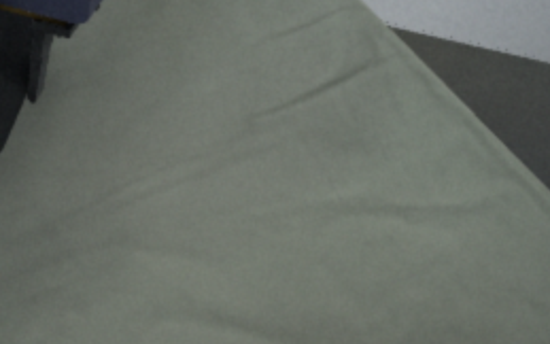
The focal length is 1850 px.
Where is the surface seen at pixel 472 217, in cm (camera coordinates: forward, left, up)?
(123.6, -13.1, -3.0)

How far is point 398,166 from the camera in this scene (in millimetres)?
1254

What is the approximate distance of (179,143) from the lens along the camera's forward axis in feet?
4.136

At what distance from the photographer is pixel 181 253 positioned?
1.218m

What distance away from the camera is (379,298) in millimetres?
1204

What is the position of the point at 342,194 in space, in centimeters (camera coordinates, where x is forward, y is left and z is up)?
(124.3, -4.6, -1.5)

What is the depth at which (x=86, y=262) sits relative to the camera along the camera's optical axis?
1.214 meters

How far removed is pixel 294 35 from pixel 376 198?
0.468ft

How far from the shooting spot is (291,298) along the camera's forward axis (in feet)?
3.948

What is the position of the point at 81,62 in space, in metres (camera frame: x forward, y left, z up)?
(1.292, 0.135, 0.077)

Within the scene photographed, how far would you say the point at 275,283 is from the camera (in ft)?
3.965

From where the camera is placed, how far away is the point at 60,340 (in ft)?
3.888

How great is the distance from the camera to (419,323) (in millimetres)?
1196
